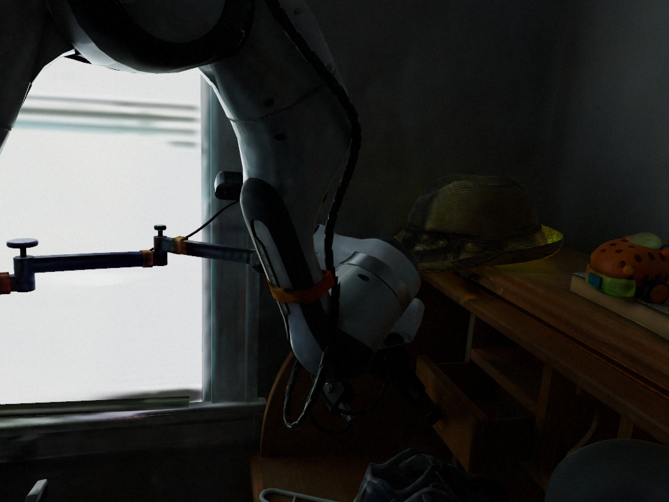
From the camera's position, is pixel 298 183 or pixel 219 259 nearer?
pixel 298 183

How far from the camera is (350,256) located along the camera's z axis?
0.62m

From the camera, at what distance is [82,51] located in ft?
1.20

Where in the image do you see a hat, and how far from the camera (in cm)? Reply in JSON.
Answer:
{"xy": [450, 216], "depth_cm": 83.0}

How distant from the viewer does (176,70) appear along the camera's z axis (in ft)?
1.16

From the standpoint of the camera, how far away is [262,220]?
0.48 metres

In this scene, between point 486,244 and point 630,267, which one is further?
point 486,244

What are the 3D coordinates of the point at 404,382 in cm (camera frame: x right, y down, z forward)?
(9.6, 18.2, 73.2)

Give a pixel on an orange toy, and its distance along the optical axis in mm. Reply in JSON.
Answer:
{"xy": [615, 262], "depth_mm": 564}

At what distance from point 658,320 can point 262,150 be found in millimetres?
418

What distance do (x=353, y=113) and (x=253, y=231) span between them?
14.5 cm

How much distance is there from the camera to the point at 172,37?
0.32m

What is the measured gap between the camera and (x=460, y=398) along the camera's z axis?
758mm

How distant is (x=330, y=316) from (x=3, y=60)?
0.34 metres

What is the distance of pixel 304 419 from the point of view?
0.58 m

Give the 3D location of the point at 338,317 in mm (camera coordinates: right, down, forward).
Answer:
(4, 67, 537)

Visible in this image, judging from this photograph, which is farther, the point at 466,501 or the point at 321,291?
the point at 466,501

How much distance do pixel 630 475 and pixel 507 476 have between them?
2.070 feet

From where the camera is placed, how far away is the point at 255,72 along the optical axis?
42.0 centimetres

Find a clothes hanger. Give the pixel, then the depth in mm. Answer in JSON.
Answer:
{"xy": [279, 491], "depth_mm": 888}
